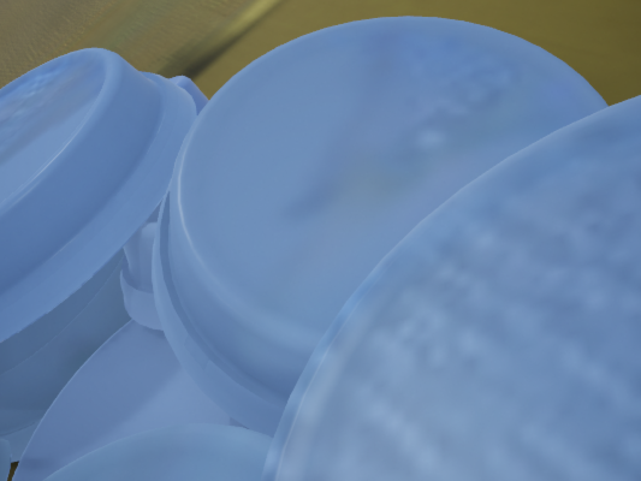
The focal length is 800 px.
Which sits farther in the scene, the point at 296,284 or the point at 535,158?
the point at 296,284

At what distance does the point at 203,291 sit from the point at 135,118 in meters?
0.058

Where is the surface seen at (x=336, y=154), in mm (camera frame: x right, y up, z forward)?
(2, 13, 124)

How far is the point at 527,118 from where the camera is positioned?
0.410 ft

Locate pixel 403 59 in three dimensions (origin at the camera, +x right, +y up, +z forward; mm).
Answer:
(14, 31, 136)

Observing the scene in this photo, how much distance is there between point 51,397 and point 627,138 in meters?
0.147

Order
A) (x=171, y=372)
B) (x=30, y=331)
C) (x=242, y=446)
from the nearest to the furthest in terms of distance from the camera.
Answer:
(x=242, y=446), (x=171, y=372), (x=30, y=331)

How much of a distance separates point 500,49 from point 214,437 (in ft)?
0.264

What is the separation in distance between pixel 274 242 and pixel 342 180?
0.015 meters

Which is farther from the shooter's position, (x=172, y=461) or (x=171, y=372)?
(x=171, y=372)

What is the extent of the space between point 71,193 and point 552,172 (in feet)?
0.328

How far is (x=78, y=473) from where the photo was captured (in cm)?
10.6

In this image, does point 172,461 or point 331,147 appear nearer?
point 172,461

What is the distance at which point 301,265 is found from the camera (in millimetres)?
112

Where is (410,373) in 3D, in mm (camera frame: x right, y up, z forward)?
(7, -10, 60)

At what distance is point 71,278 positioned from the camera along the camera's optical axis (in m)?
0.143

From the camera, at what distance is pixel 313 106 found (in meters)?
0.131

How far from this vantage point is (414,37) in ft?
0.456

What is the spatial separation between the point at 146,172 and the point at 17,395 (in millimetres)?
64

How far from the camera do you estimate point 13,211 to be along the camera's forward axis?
0.461 feet

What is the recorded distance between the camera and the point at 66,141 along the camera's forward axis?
147 mm

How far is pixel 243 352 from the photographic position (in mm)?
112

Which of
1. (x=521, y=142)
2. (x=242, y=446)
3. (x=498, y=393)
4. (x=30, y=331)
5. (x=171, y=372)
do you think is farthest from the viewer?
(x=30, y=331)
